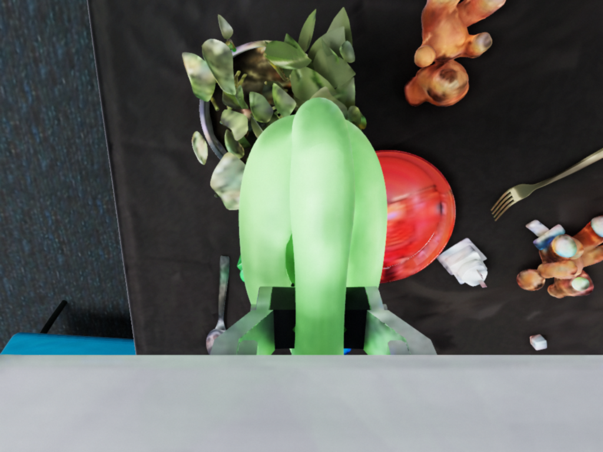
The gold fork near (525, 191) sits 54.4 cm from the camera.
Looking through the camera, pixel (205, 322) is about 64.7 cm away.
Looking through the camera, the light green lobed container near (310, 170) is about 11.7 cm away.
